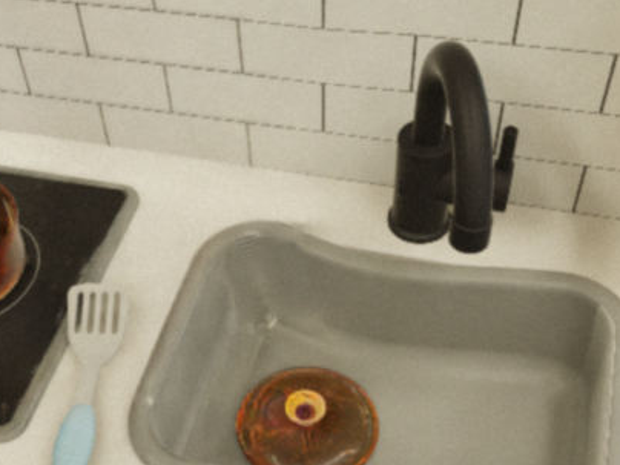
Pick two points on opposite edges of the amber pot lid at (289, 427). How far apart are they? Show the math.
Physical size ≈ 8.2 cm
Edge pixels: (236, 427), (378, 427)
Size in the image = 378 - 236 = 142 px
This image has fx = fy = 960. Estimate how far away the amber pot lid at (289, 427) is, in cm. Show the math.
Depth = focal length × physical size / size in the image = 960 × 8.2 / 142 = 55.4 cm
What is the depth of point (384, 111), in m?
0.551
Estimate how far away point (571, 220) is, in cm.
55.8
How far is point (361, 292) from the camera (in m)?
0.558
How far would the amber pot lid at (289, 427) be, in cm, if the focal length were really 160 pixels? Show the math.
Depth = focal length × physical size / size in the image = 160 × 8.2 / 142 = 9.2 cm
